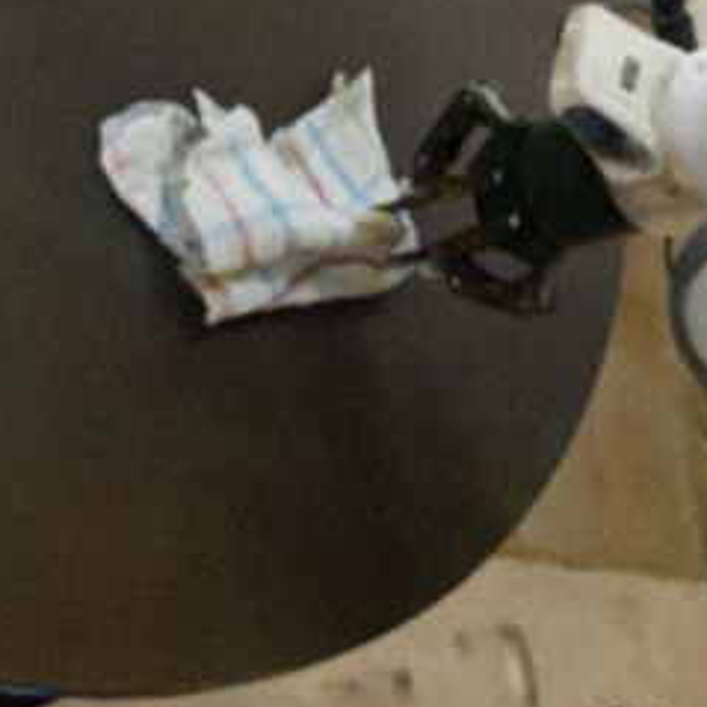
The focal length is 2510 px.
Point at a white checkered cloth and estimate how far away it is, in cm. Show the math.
Pixel: (187, 193)
Edges: (241, 107), (278, 307)
Span in the image = sqrt((278 - 241)^2 + (307 - 107)^2) = 203 px
Real span: about 11.6 cm
Distance = focal length * real span / span in the image = 2510 * 11.6 / 203 = 143.4 cm
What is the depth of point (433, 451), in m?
1.462
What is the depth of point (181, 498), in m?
1.326
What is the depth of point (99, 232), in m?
1.363
